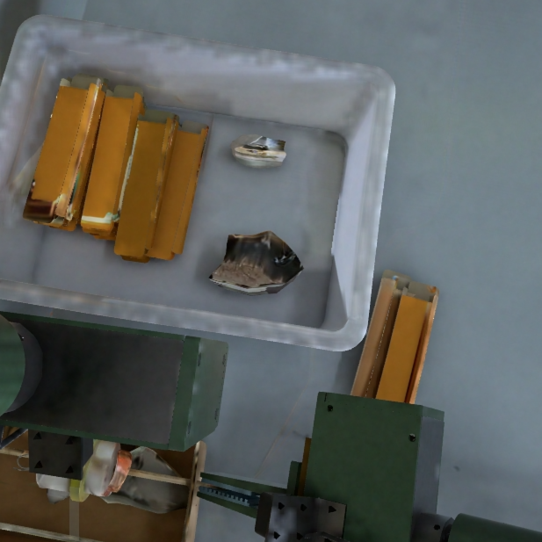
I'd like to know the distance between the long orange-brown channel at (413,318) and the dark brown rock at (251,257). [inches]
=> 5.6 inches.
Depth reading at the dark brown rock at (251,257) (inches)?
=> 18.2 inches.
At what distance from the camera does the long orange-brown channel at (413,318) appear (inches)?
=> 18.7 inches.
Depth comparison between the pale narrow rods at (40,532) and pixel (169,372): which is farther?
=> The pale narrow rods at (40,532).
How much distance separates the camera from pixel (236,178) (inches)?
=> 21.4 inches.
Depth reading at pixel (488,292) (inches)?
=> 20.6 inches.
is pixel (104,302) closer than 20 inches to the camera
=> Yes.
